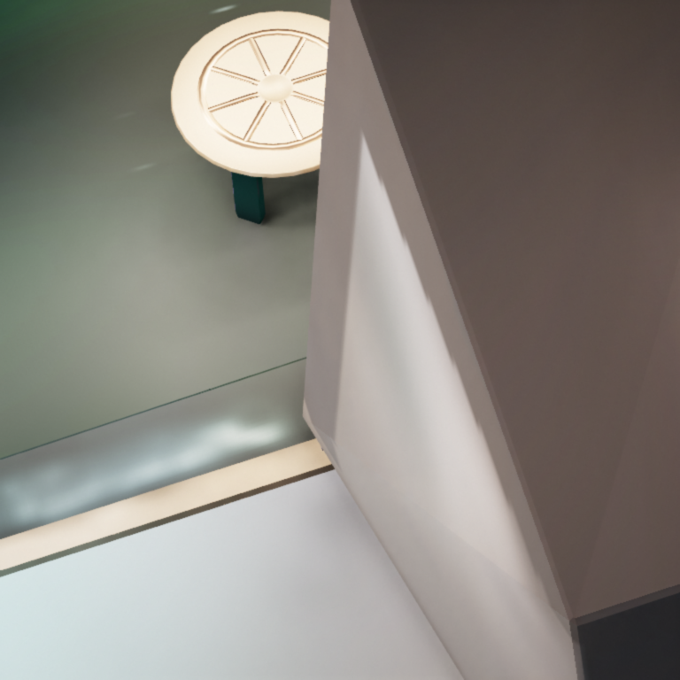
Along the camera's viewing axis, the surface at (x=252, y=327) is 1.132 metres out.
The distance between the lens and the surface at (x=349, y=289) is 0.924 metres.
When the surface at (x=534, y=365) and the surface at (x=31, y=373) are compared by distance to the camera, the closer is the surface at (x=534, y=365).
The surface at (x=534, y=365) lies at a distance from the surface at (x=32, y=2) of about 0.593 metres.
